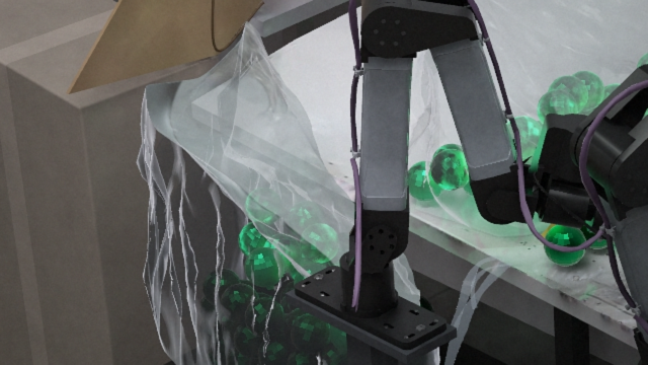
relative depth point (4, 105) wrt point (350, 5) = 1.00m.
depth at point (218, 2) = 3.77m.
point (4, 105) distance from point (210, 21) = 0.35m.
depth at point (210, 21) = 3.77m.
